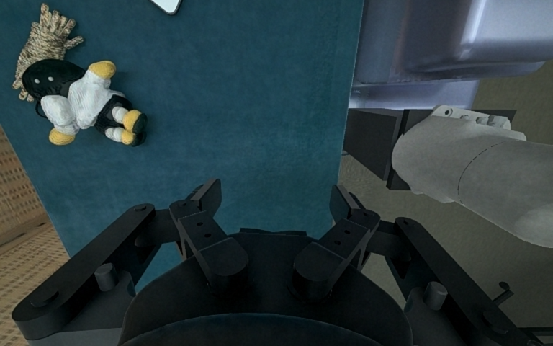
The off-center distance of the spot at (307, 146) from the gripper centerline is 6.0 centimetres to the right.
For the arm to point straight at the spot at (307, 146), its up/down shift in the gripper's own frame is 2.3 centimetres down.
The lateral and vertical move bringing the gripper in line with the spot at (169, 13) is 18.4 centimetres to the left and 20.4 centimetres up.
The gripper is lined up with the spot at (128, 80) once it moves 28.4 centimetres to the left and 10.4 centimetres up.
